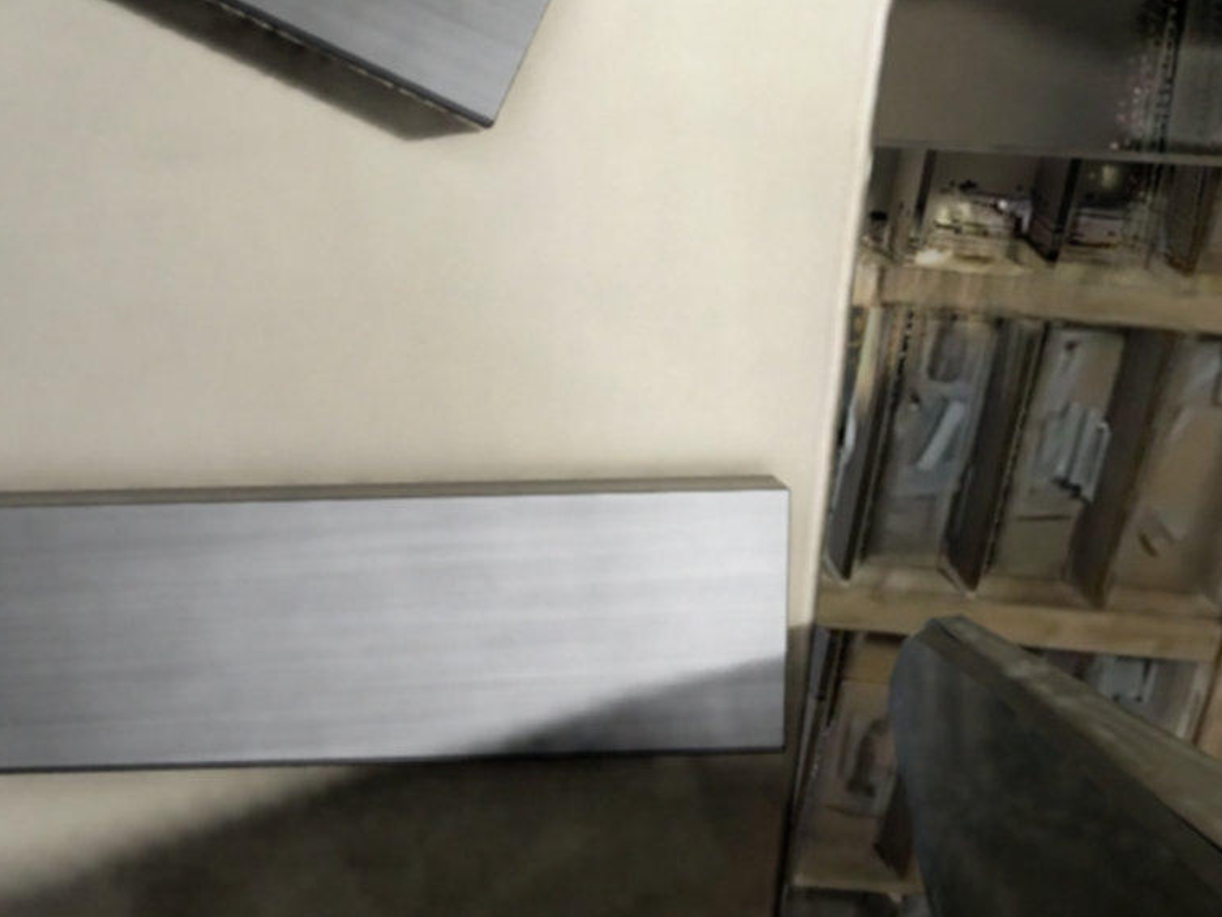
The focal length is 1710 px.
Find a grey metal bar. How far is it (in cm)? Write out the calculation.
Position in the image: (576, 647)
Opposite edges: (366, 484), (372, 763)
Span in the image = √((372 - 366)² + (763 - 484)²) = 279 px
Actual span ≈ 2.4 cm
Depth = focal length × actual span / span in the image = 1710 × 2.4 / 279 = 14.7 cm
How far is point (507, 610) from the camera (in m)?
0.143
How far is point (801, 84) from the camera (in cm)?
14.2
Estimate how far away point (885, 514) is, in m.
0.517
